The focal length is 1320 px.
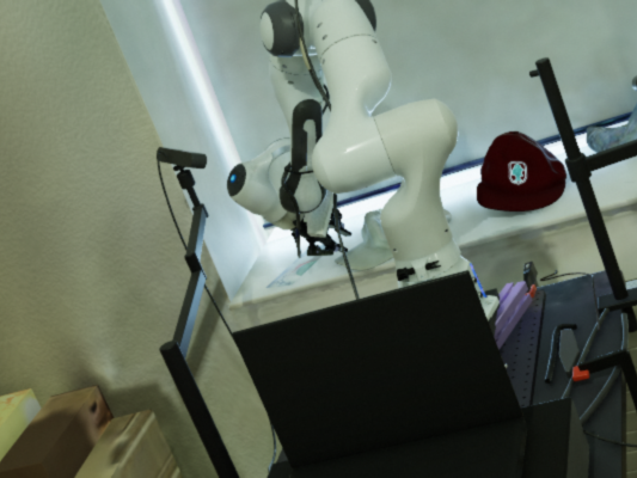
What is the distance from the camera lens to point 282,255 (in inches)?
122.91

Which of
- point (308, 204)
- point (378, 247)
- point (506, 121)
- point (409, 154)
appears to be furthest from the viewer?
point (506, 121)

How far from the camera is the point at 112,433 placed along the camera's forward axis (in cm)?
294.9

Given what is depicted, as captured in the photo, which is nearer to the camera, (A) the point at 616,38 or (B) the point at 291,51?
(B) the point at 291,51

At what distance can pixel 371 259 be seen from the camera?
9.309 feet

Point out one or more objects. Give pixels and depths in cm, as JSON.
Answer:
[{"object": "red cap", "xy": [536, 185], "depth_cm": 282.2}]

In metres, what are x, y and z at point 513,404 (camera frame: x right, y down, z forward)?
(0.272, 0.231, 1.844)

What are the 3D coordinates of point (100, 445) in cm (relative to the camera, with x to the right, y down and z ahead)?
(-48.2, 45.7, 291.3)

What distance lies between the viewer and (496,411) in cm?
185.4

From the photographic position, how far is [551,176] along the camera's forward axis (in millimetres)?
2828

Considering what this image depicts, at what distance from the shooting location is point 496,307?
7.575ft

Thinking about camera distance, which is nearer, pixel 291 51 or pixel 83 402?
pixel 291 51

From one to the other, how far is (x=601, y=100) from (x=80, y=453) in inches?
55.42

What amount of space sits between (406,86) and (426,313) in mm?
1322

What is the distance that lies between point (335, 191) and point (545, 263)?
686 mm

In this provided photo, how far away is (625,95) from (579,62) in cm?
12.9

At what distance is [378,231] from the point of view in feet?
9.449

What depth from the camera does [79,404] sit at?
9.746 feet
